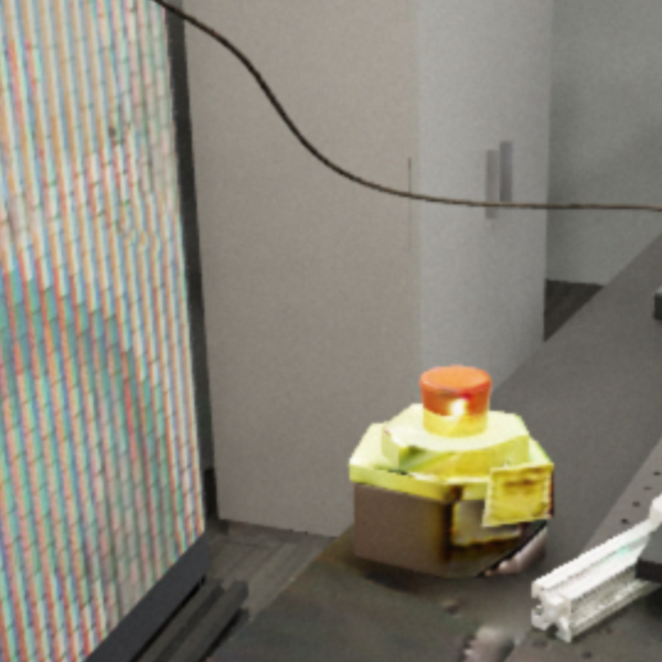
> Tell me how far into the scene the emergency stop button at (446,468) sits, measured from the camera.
The emergency stop button at (446,468) sits about 74.5 cm away.
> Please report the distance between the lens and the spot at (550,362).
I'd estimate 110.7 cm.
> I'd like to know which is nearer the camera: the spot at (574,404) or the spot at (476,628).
The spot at (476,628) is closest.
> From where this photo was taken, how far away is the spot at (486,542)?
Looks like 75.4 cm.
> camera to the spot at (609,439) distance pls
The depth is 95.1 cm.
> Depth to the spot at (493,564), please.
75.9 cm from the camera.
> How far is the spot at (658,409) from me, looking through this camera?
Around 100.2 cm.
